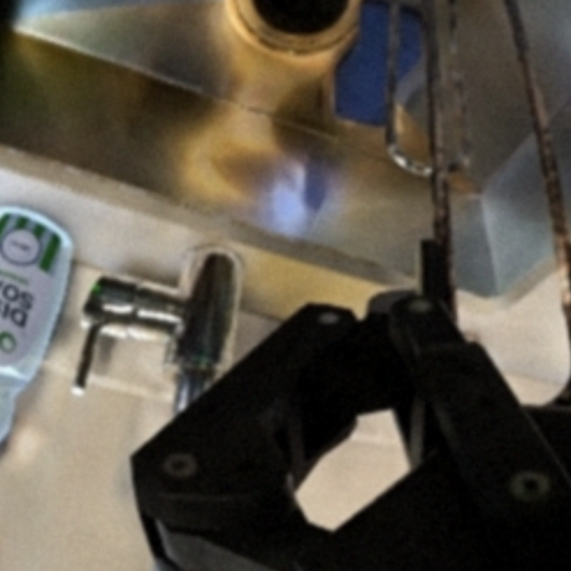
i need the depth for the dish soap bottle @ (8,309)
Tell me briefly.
It's 436 mm away.
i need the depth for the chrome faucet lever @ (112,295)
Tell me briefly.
It's 457 mm away.
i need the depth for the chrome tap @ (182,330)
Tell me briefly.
It's 463 mm away.
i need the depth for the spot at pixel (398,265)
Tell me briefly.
It's 554 mm away.
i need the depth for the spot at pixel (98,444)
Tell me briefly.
It's 490 mm away.
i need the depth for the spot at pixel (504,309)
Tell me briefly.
It's 560 mm away.
